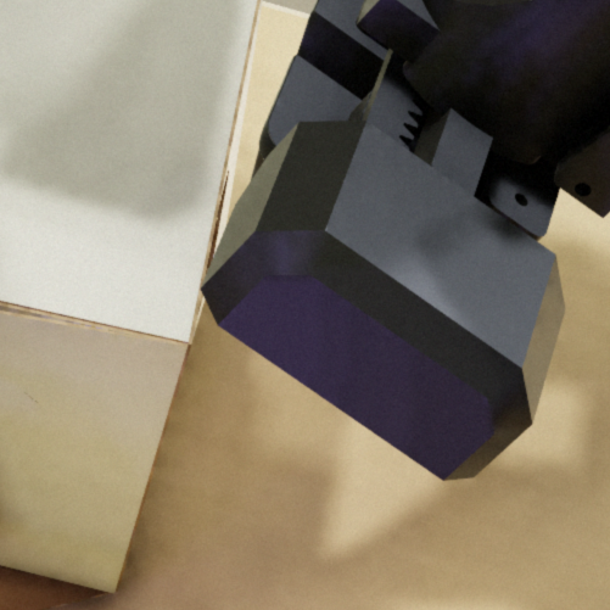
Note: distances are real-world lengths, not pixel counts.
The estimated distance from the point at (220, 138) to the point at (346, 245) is 0.120 m.
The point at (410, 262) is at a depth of 0.641 m.
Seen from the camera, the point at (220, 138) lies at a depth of 0.749 m.
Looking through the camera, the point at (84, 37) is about 0.758 m away.
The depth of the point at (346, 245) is 0.634 m.
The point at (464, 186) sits 0.673 m from the camera.
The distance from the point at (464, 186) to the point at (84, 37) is 0.119 m.
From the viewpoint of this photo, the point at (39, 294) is 0.723 m away.
